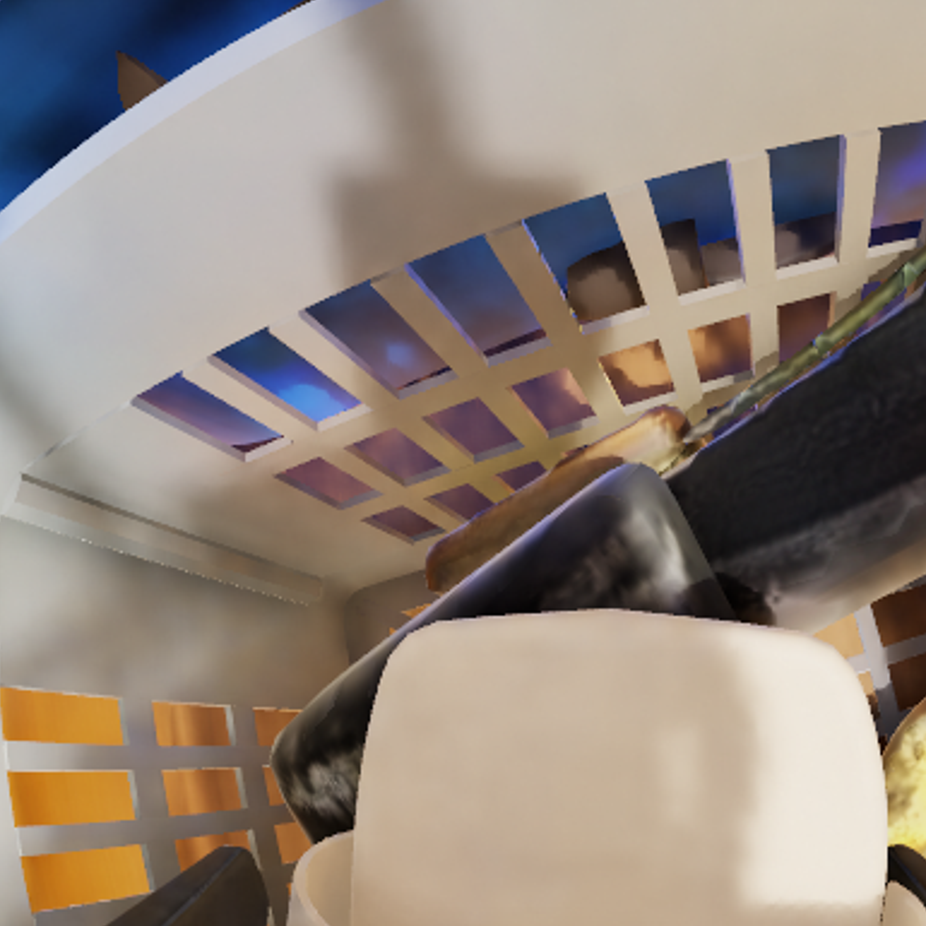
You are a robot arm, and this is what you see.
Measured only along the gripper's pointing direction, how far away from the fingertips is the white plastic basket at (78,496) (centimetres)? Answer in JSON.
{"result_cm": 3.5}
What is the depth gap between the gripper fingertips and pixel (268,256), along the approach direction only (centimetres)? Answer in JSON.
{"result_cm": 1.8}
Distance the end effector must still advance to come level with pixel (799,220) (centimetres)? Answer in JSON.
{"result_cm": 11.8}
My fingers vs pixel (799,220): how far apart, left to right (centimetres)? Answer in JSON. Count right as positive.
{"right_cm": 6.0}
